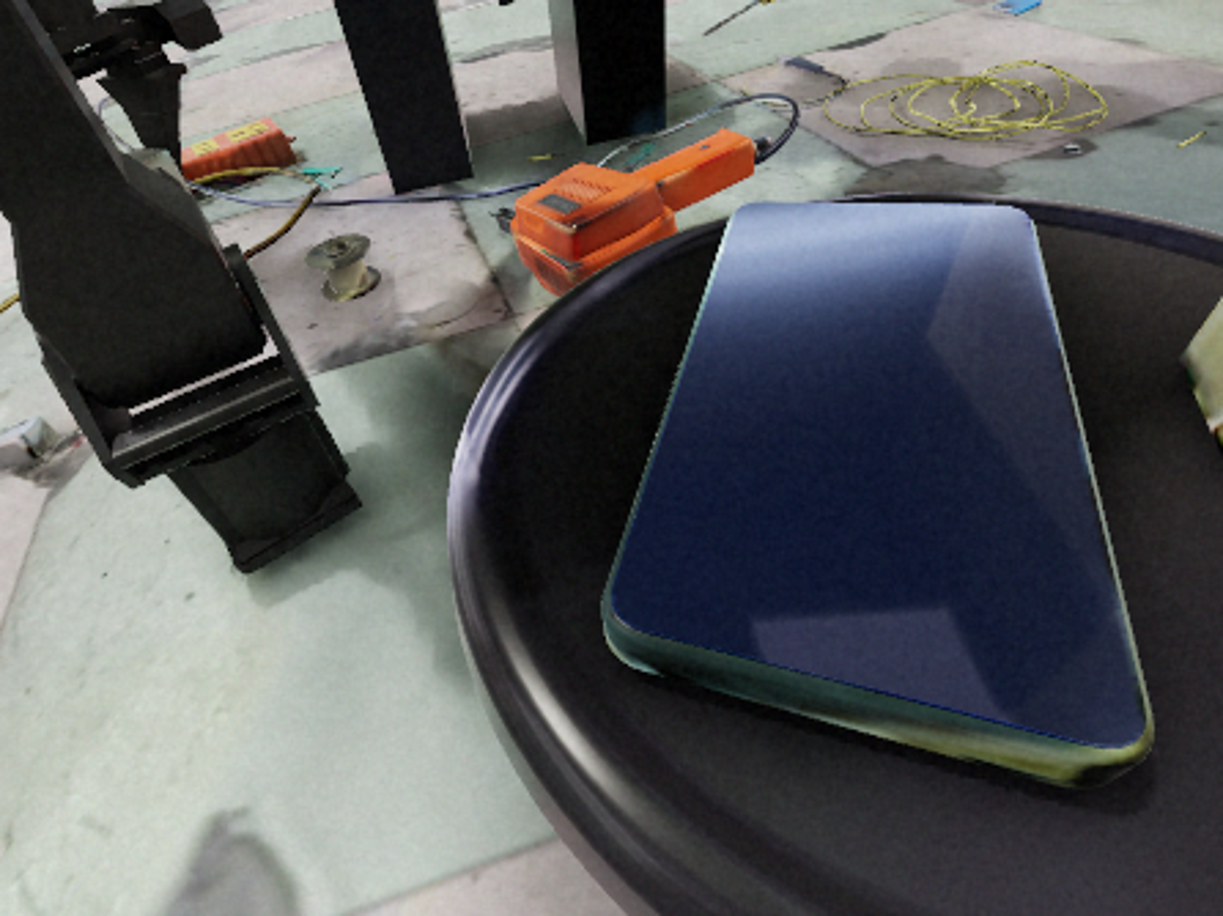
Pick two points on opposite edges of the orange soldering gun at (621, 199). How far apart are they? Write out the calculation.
True size ≈ 16.5 cm
Edges: (521, 256), (739, 134)
Size in the image = √((739 − 521)² + (256 − 134)²) = 250 px
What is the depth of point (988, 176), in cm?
44.7
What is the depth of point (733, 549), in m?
0.119
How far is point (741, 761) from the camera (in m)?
0.110
